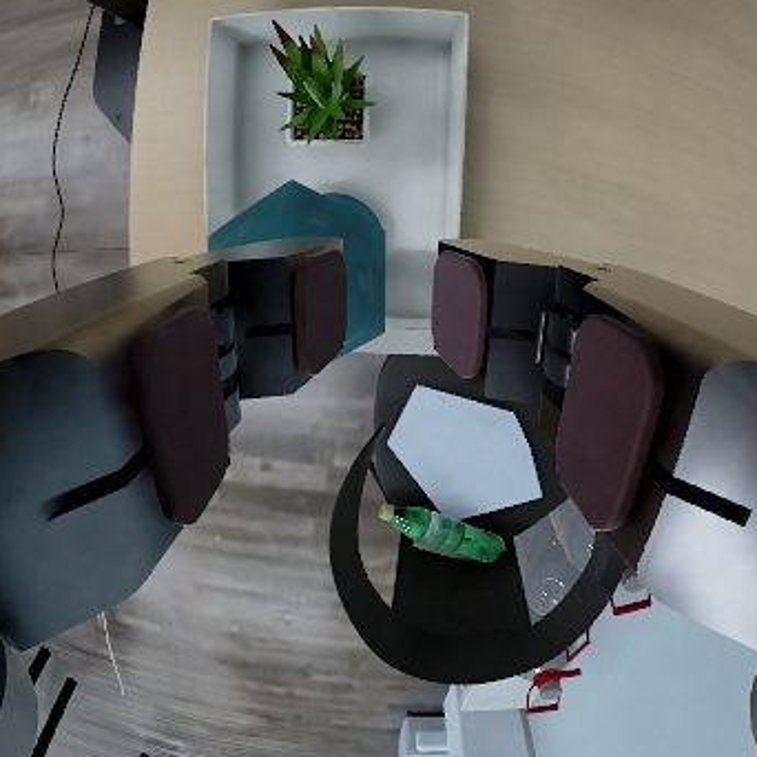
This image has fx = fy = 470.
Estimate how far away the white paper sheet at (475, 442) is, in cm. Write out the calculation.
Physical size ≈ 23.2 cm
Endpoints: (403, 463), (521, 429)
Apparent size = √((521 − 403)² + (463 − 429)²) = 123 px
Distance from the camera = focal length × physical size / apparent size = 470 × 23.2 / 123 = 88.7 cm
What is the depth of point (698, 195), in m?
0.32
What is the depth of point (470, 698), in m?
1.44
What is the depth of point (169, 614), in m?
1.64
